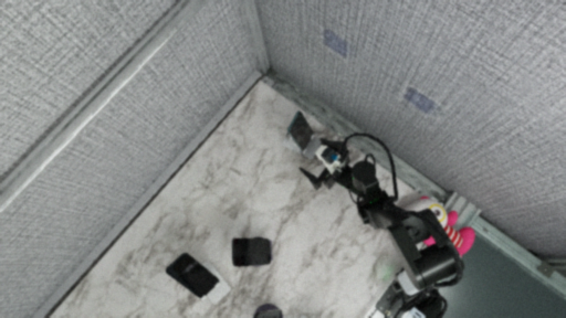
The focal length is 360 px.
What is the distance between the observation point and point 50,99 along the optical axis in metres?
0.68

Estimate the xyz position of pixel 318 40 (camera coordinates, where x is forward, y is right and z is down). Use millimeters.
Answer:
(896, 88, -292)

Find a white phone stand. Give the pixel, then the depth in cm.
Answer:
(316, 142), 114.6 cm

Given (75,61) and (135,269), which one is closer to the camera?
(75,61)

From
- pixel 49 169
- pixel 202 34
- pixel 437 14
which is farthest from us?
pixel 202 34

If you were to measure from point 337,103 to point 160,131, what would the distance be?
21.35 inches

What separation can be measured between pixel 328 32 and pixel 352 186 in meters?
0.39

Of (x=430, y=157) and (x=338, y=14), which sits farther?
(x=430, y=157)

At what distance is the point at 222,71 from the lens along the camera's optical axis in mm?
1114

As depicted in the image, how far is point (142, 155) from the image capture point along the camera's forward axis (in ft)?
3.46

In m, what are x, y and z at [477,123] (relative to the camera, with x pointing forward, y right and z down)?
(0.735, 0.391, -0.072)

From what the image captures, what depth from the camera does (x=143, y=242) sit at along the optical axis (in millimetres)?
1117

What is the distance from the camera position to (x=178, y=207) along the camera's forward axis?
1.14 meters

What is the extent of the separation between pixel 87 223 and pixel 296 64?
0.77 meters

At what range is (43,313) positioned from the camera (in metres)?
1.10

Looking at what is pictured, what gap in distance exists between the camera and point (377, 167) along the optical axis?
1117 millimetres

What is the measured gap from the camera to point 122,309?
1070mm

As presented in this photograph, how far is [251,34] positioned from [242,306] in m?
0.79
